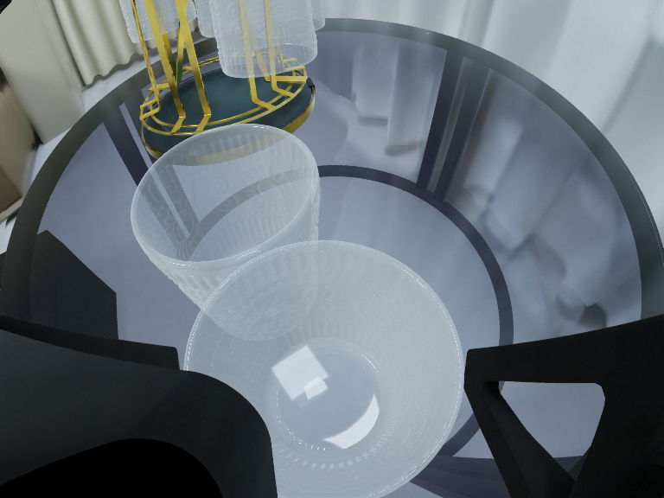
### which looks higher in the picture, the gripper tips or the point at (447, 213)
the point at (447, 213)

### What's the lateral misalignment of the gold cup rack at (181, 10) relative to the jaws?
10.6 centimeters left

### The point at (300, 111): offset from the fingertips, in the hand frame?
2.7 centimeters left, 16.9 centimeters up and 19.7 centimeters forward

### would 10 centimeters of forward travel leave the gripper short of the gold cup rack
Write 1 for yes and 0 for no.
0

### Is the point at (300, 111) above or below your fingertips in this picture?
above

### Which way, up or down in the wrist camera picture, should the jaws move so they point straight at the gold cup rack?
up

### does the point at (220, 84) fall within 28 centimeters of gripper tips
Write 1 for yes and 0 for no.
0

